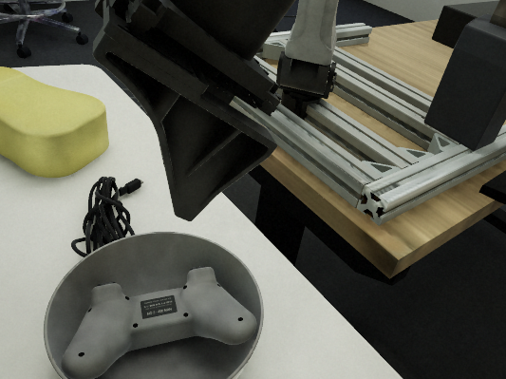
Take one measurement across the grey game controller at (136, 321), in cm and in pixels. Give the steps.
True span ≈ 12.8 cm
Opposite edges: (74, 336), (234, 298)
Span in the image = sqrt((234 - 74)^2 + (336 - 298)^2) = 164 px
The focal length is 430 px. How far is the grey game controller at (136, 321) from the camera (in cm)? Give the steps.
Depth = focal length * true span / span in the image = 430 * 12.8 / 164 = 33.6 cm
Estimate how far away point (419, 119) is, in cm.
67.2
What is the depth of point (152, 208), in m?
0.536
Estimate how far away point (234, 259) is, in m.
0.403
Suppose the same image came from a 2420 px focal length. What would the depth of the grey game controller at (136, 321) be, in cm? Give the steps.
Depth = focal length * true span / span in the image = 2420 * 12.8 / 164 = 188.9 cm
